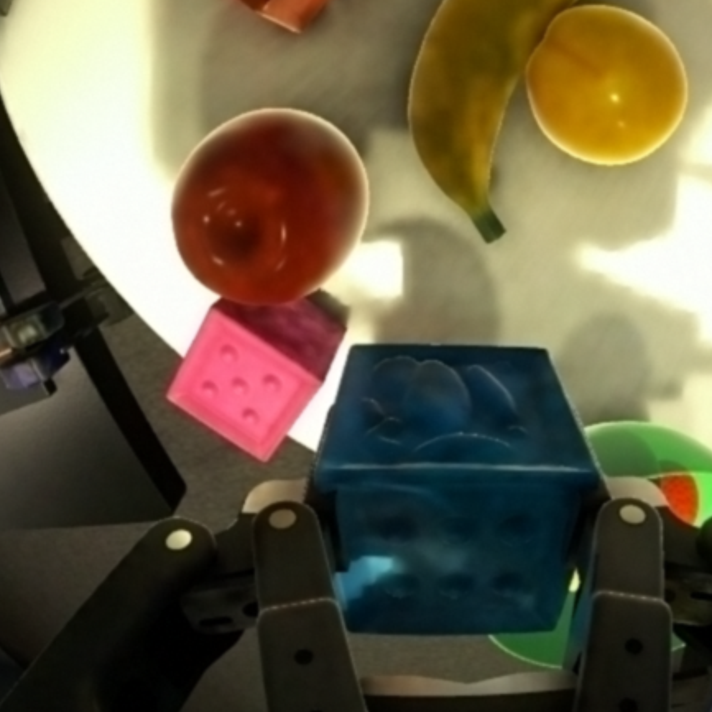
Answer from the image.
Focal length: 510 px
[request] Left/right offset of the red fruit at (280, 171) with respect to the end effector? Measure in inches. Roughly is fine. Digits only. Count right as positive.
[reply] -2
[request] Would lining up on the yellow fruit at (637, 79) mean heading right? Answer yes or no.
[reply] yes
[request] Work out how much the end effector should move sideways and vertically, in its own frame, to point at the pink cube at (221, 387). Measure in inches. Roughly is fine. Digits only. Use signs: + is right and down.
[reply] [-4, 1]
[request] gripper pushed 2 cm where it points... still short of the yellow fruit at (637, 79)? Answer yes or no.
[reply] yes
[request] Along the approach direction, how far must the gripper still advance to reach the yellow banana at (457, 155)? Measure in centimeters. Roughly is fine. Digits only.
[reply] 8
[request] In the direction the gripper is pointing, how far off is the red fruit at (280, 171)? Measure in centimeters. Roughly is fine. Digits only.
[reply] 5
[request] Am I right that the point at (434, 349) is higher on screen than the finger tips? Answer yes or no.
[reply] yes
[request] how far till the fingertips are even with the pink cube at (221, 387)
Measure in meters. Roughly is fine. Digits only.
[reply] 0.07
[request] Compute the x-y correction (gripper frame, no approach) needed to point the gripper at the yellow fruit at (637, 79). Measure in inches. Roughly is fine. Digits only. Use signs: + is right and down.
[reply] [2, -4]
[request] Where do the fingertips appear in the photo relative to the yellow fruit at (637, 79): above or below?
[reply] below
